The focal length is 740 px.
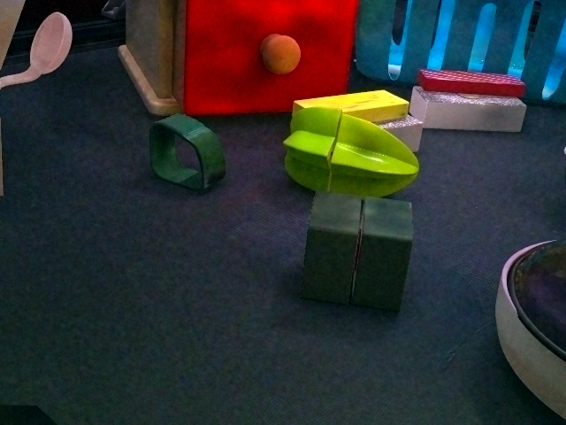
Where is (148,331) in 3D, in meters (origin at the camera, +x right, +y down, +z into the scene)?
(-0.054, 0.047, 0.296)

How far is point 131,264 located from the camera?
339 mm

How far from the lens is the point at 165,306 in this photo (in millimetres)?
312

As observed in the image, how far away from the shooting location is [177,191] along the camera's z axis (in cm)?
41.0

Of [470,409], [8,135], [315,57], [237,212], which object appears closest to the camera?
[470,409]

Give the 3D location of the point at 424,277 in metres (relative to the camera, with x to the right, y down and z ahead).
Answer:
(0.067, 0.031, 0.352)

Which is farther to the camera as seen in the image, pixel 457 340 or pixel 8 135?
pixel 8 135

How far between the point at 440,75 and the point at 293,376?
332mm

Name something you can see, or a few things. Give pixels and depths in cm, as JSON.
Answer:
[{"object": "rice", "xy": [456, 108], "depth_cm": 53.2}, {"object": "dark green band", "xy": [180, 124], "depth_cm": 41.1}, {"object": "dark green block", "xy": [327, 250], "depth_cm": 31.1}, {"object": "dark green cube", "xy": [386, 224], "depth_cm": 31.4}, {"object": "red striped block", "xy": [432, 78], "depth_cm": 53.8}]

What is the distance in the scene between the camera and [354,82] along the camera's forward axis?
24.54 inches

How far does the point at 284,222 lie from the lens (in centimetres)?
38.9

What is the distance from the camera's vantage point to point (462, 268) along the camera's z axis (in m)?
0.363

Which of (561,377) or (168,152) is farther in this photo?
(168,152)

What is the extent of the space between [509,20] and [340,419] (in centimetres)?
40.9

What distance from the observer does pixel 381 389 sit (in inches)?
10.92

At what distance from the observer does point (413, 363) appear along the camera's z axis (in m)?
0.293

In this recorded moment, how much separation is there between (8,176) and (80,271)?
0.109m

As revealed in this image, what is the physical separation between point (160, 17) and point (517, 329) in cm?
32.1
